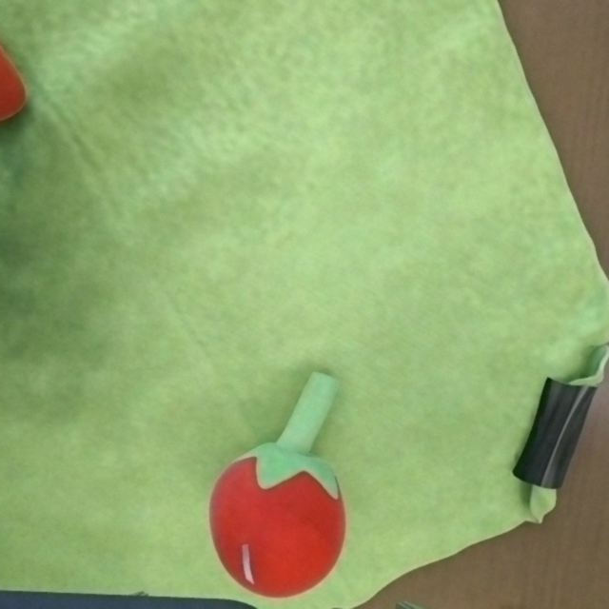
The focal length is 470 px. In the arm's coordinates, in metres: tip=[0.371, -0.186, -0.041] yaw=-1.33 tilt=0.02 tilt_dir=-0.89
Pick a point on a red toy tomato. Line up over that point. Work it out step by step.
Red toy tomato: pixel (297, 545)
Going straight down, the gripper lands at: (272, 580)
Error right in the picture ≈ 0.007 m
Error up in the picture ≈ 0.012 m
Picture right, in the arm's axes = (cos(yaw), sin(yaw)) = (cos(-1.33), sin(-1.33)) = (0.238, -0.971)
Picture up, in the arm's axes = (-sin(yaw), cos(yaw)) = (0.971, 0.238)
Move = error right × picture right + error up × picture up = 0.007 × (0.238, -0.971) + 0.012 × (0.971, 0.238) = (0.013, -0.004) m
Goal = tip + move = (0.371, -0.186) + (0.013, -0.004) = (0.384, -0.190) m
Distance to move = √(0.013² + (-0.004)²) = 0.014 m
Already lined up (within 0.02 m)? 0.014 < 0.02, so yes
